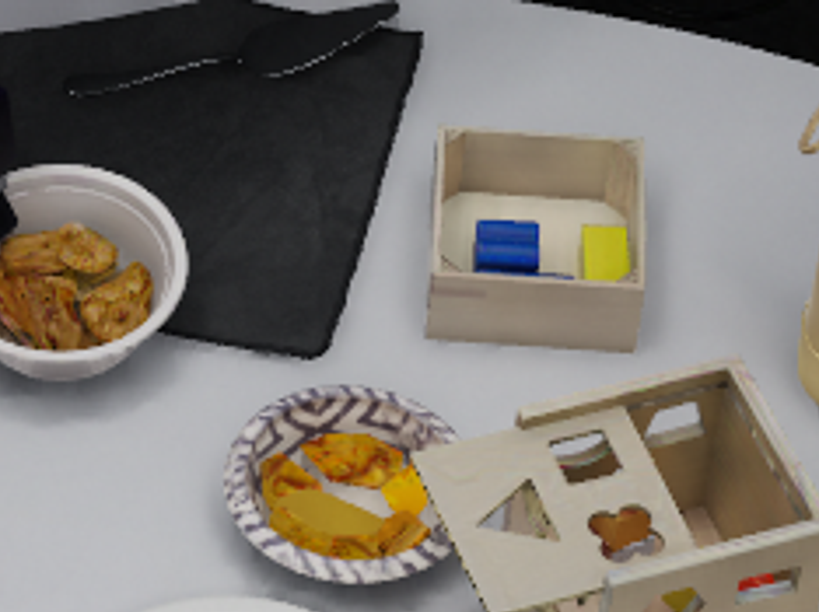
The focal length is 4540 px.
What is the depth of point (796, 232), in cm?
290.1
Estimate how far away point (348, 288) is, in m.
2.843
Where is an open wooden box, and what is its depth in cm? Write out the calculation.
Location: (484, 309)
Edges: (431, 231), (643, 246)
Size in pixels = sqrt((643 - 431)**2 + (246 - 231)**2) = 213 px
True size ~ 13.6 cm
Distance from the camera = focal length * true size / size in pixels = 4540 * 13.6 / 213 = 289.9 cm
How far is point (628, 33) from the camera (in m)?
3.013
